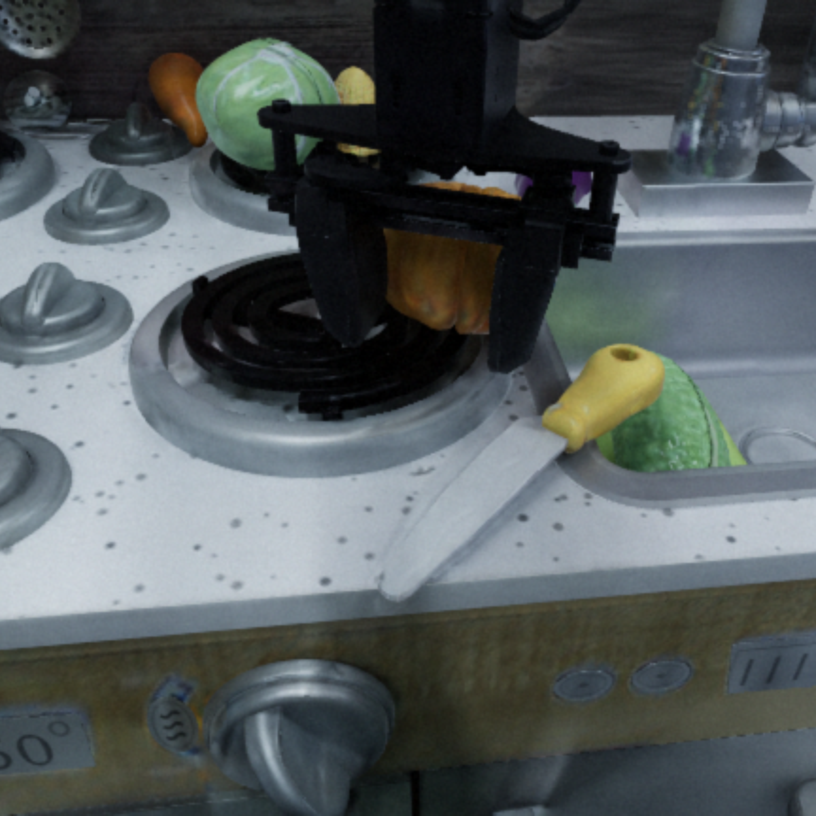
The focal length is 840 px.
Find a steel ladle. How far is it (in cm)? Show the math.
Location: (46, 110)
Opposite edges: (37, 70), (37, 131)
Span in the image = 131 − 70 = 61 px
Physical span ≈ 3.6 cm
Depth = focal length × physical span ÷ span in the image = 840 × 3.6 ÷ 61 = 49.6 cm
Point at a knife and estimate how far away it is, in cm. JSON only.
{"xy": [588, 403], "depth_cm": 26.5}
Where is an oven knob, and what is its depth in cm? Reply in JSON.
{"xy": [293, 750], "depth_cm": 23.6}
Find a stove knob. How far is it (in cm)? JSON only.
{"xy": [34, 305], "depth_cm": 29.8}
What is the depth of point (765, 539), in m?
0.24
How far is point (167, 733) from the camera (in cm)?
25.6
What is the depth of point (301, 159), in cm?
39.9
